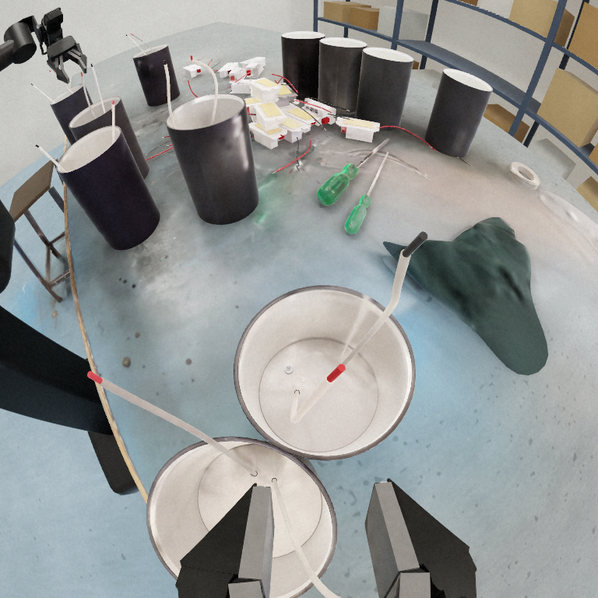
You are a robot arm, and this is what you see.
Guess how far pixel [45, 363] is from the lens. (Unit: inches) 20.0 in
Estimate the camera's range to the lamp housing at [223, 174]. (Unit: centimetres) 35.2 cm
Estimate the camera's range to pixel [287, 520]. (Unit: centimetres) 14.5 cm
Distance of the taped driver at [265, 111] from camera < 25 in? Yes
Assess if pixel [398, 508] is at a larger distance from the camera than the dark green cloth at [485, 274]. No
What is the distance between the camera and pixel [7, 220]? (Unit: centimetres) 30.9 cm
